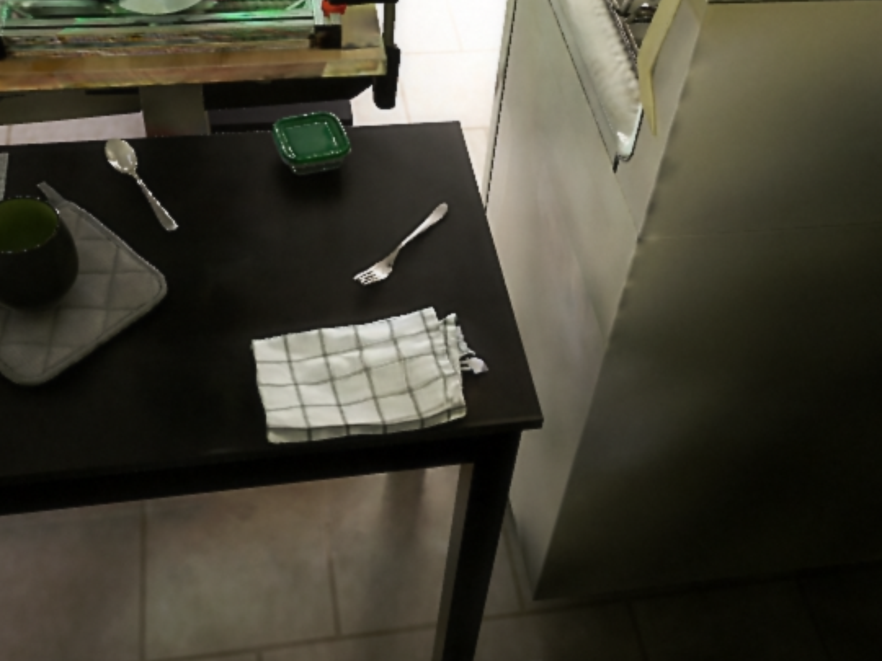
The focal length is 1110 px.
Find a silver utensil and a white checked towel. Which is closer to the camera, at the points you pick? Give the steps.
Silver utensil: at (124, 159), depth ≈ 141.3 cm
White checked towel: at (319, 374), depth ≈ 119.0 cm
Compare the depths: 119.0 < 141.3
Answer: white checked towel
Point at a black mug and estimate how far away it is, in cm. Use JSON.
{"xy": [10, 230], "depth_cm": 122.6}
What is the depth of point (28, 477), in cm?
110.3
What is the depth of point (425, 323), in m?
1.23
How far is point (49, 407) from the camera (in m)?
1.15
